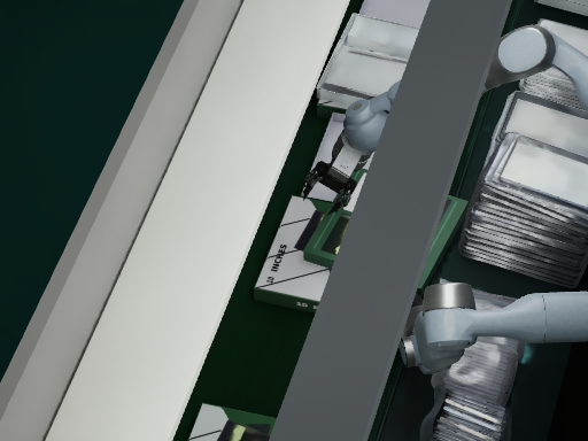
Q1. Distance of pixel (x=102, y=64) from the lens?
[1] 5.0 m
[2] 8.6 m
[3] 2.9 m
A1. 1

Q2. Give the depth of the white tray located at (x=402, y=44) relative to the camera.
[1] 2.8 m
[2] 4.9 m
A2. 2

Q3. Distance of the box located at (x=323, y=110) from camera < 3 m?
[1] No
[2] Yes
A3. 1

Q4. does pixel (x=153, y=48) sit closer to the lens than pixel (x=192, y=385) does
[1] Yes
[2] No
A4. 2

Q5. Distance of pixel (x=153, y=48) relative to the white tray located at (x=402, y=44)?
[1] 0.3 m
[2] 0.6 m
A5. 2

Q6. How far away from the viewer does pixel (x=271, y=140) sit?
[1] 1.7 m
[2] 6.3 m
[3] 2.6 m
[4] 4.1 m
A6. 4

